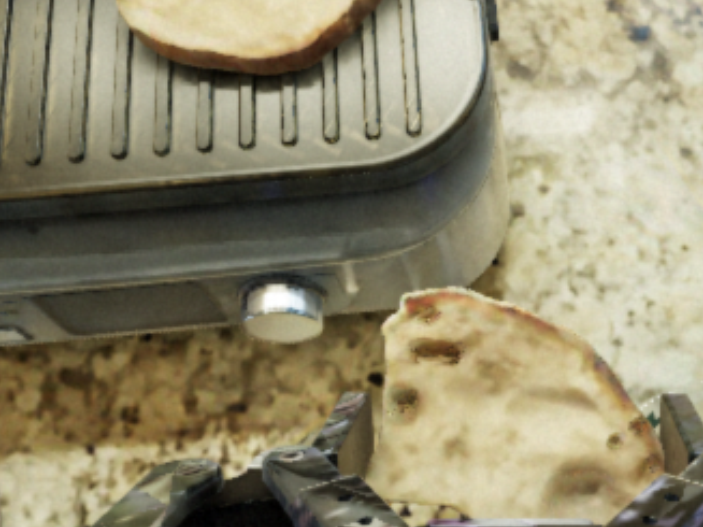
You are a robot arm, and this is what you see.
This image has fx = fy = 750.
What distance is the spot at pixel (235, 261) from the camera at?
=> Somewhere near 28.6 centimeters.
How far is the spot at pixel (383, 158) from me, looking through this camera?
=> Close to 26.0 centimeters.
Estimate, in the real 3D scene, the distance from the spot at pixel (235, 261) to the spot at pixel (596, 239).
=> Somewhere around 15.9 centimeters.
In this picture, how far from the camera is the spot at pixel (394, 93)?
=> I'd say 26.7 centimeters.
